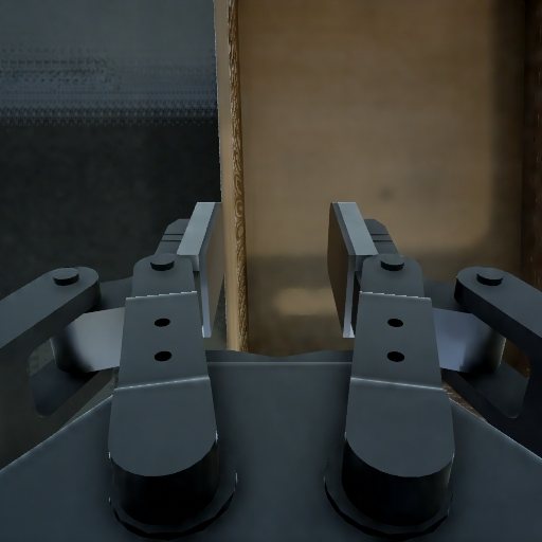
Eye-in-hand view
1. Find the distance between point (185, 356) and the camera. Answer in centimetres. Leave out the unit.
7.8
2. What's the z-distance of point (122, 250) from the camera in centimetres? Leave out the unit.
29.0
3. What's the depth to point (454, 308) in centimetres? Leave out the unit.
10.9
